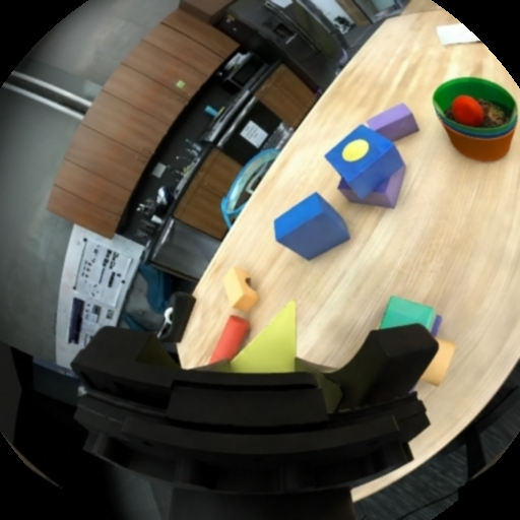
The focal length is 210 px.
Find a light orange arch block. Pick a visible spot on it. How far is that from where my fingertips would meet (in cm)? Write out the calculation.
Where the fingertips would meet: pixel (260, 362), depth ≈ 14.9 cm
Light orange arch block: pixel (236, 295), depth ≈ 36.4 cm
Forward = object depth − fingertip depth = 36.4 − 14.9 = 21.5 cm
Right of the fingertips ≈ -4.1 cm
Down from the fingertips ≈ -1.7 cm
Distance = √(forward² + right² + down²) = √(21.5² + (-4.1)² + (-1.7)²) = 22.0 cm
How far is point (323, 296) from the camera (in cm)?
28.1
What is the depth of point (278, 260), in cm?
37.5
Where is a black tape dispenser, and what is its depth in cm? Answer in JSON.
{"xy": [174, 314], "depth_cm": 53.0}
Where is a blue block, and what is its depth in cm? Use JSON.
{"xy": [376, 170], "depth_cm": 20.8}
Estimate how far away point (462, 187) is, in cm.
16.6
